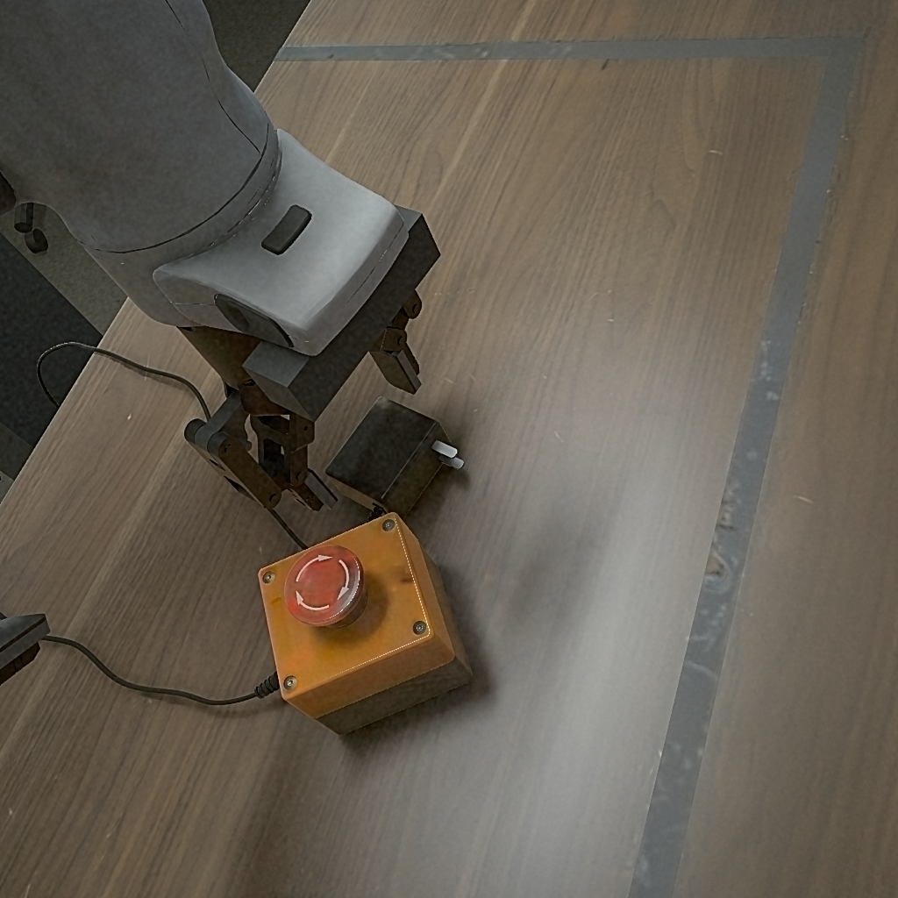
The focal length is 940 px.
Prompt: Planning a pinch grasp on the black block at (402, 466): how wide is it? Round it.
Response: Approx. 7 centimeters

Prompt: Please tell me the depth of the black block at (402, 466) as seen from the camera. Round it.
Response: Approx. 51 centimeters

